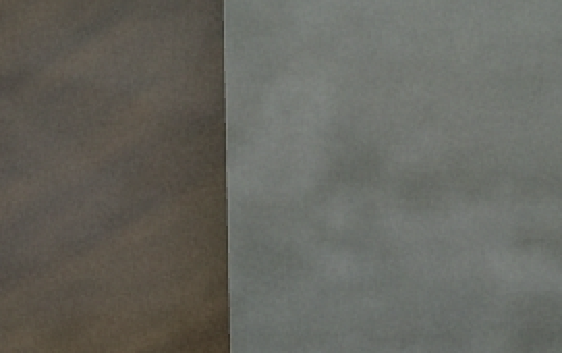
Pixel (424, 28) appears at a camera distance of 3.7 inches.
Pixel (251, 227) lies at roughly 3.9 inches from the camera.
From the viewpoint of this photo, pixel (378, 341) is 4.0 inches away.
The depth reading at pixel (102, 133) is 4.0 inches.
